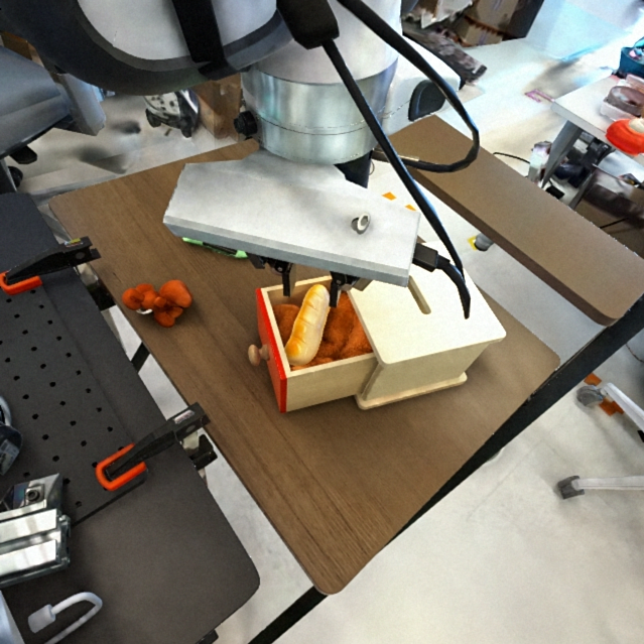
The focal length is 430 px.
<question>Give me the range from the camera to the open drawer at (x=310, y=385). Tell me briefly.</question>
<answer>0.449 meters or so.</answer>
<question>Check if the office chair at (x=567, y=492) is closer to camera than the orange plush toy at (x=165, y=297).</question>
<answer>no</answer>
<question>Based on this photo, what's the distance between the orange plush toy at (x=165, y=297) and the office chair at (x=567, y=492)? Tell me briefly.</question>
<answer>Roughly 1.217 meters in a straight line.</answer>
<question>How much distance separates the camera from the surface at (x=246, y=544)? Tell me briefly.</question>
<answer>It's roughly 1.040 meters from the lens.</answer>
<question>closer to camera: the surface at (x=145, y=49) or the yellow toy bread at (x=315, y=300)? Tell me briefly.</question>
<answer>Looks like the surface at (x=145, y=49).</answer>
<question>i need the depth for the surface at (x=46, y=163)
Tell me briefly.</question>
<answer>It's roughly 1.678 meters from the lens.</answer>
